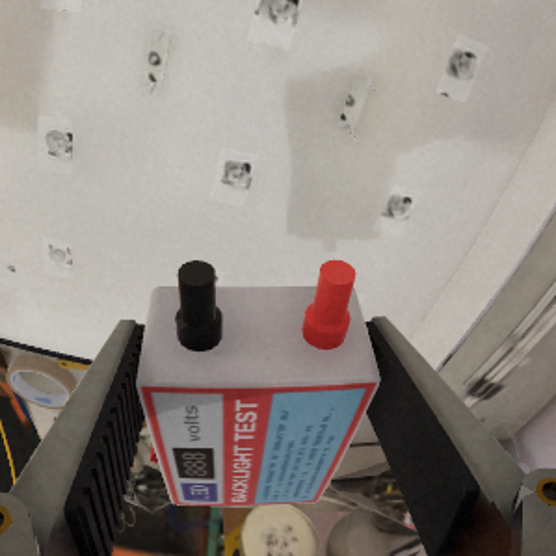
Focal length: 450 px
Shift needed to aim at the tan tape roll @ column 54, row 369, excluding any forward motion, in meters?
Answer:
The in-plane displacement between the gripper axis and the tan tape roll @ column 54, row 369 amounts to 0.200 m left and 0.209 m down.
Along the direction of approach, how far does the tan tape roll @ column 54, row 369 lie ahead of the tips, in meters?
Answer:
In the gripper's forward direction, the gap from the tips to the tan tape roll @ column 54, row 369 measures 0.305 m.
